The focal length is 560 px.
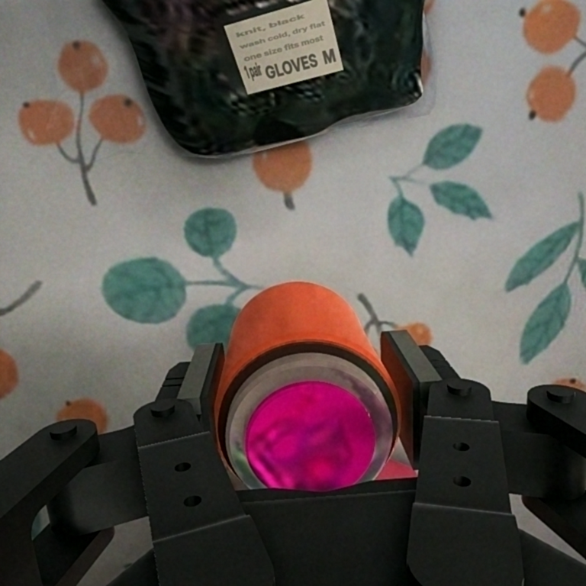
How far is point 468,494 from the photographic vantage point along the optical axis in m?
0.07

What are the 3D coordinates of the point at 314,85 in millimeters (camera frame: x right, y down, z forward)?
(8, -78, 209)

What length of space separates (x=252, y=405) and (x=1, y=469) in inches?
1.96

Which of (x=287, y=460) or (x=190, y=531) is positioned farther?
(x=287, y=460)

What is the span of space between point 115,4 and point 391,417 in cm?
17.9

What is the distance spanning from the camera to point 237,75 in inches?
8.21

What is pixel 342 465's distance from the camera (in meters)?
0.12

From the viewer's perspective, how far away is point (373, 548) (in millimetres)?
74

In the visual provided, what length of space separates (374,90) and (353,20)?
1.03 inches

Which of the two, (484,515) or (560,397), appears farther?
(560,397)

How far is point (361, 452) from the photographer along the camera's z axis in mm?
124

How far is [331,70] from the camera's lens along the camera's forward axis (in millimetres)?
205

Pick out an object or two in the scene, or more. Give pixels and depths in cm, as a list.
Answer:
- orange cylinder (312, 367): 12.1 cm

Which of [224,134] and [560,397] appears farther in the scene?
[224,134]

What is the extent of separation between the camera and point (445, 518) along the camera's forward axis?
0.218 feet

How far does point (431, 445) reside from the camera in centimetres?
8.7

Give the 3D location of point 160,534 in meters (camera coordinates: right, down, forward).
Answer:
(-0.017, 0.031, 0.071)

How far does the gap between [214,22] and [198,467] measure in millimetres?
170
